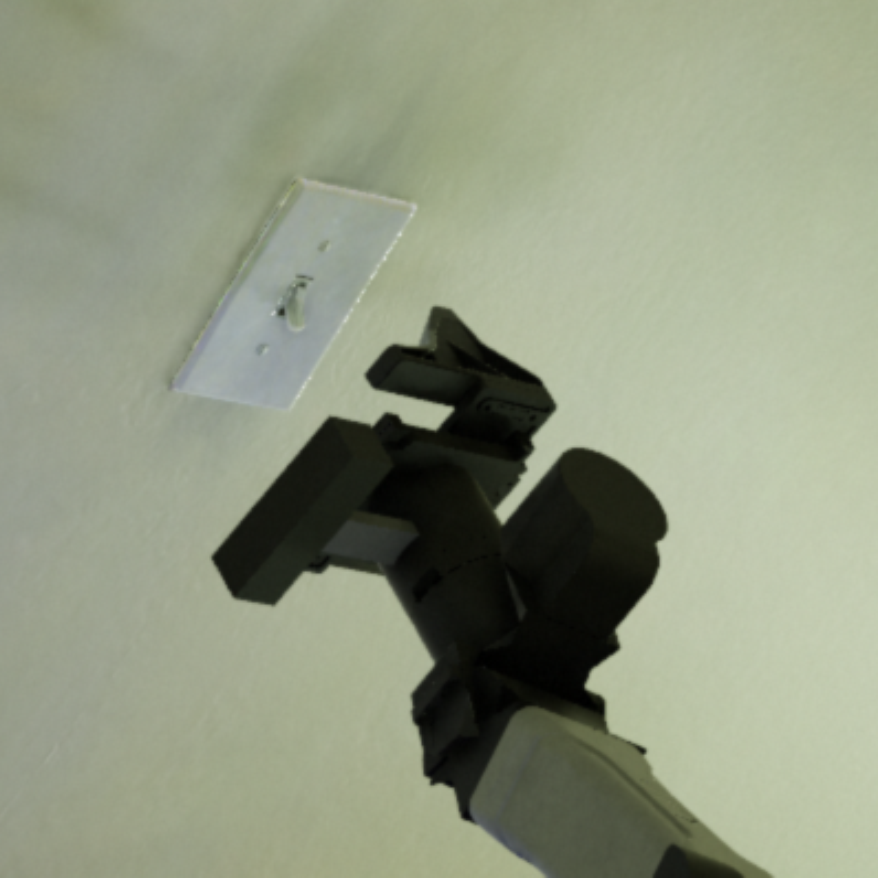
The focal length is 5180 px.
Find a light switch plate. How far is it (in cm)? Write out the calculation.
Location: (314, 243)
Edge pixels: (226, 401), (357, 191)
Apparent size = sqrt((357 - 226)**2 + (401 - 191)**2) = 248 px
True size ~ 12.3 cm
Depth = focal length * true size / apparent size = 5180 * 12.3 / 248 = 256.9 cm
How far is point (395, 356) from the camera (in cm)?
227.9
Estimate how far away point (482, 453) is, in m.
2.31
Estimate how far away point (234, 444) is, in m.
2.50
